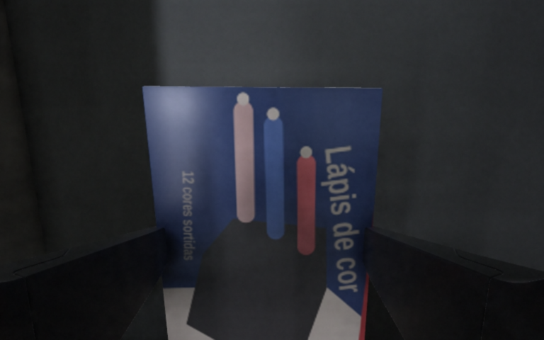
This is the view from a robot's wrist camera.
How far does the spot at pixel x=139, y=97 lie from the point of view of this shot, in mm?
167 millimeters
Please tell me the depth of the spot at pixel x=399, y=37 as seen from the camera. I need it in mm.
163 millimeters
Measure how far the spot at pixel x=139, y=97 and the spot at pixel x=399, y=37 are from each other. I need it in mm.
195 millimeters
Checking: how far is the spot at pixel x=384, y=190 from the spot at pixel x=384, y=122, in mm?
54 millimeters
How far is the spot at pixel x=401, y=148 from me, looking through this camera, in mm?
177 millimeters
